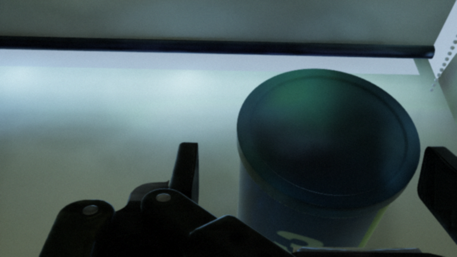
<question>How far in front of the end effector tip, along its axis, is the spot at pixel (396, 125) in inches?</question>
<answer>0.7</answer>
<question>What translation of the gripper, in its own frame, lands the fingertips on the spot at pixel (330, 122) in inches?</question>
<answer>right: 0.6, up: 0.3 and forward: 0.7</answer>
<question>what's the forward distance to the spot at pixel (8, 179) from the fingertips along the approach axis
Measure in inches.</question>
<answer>8.2</answer>
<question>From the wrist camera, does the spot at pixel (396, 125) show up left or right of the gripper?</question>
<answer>right</answer>
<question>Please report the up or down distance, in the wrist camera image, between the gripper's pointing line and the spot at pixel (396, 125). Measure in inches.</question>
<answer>up: 0.2</answer>
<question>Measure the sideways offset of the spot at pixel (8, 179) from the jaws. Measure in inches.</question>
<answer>left: 9.9</answer>
